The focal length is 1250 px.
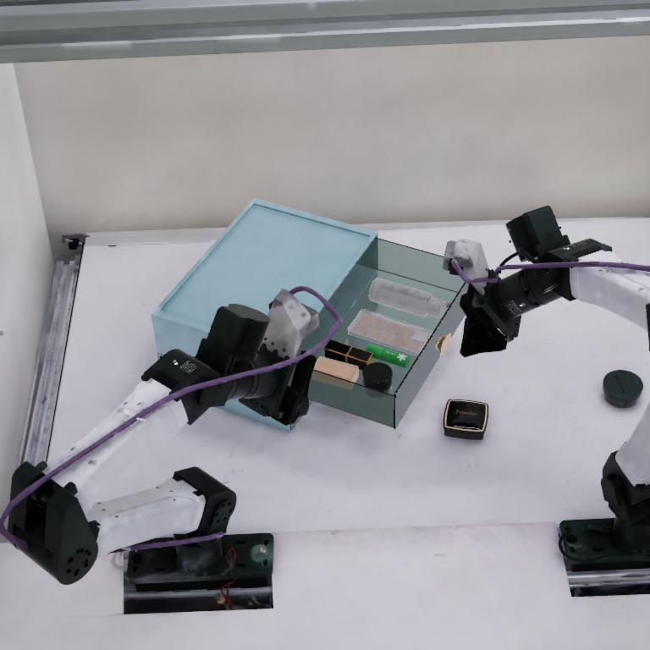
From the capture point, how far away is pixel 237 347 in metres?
1.56

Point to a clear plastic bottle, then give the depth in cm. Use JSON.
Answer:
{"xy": [409, 300], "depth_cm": 197.5}

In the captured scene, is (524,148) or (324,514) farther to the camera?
(524,148)

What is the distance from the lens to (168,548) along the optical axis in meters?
1.73

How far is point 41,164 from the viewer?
2.22 m

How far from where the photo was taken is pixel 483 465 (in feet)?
6.15

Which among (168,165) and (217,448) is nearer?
(217,448)

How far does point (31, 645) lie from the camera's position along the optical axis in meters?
1.66

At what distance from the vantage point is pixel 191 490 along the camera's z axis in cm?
162.9

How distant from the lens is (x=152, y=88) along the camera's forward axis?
212.5 centimetres

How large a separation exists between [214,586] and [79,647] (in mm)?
199

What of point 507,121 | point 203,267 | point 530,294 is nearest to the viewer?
point 530,294

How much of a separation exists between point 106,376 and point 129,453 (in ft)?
1.94

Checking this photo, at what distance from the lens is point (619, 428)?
1921 millimetres

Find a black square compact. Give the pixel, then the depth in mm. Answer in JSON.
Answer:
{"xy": [465, 413], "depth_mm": 1920}

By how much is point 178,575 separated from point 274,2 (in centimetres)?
101.5

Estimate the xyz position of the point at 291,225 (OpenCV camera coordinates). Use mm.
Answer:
(-55, -165, 2065)

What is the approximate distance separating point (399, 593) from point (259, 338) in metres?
0.41

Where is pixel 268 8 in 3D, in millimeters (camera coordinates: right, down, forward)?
(-40, -226, 893)

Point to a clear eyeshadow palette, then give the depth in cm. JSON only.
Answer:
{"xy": [375, 322], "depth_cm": 196.9}
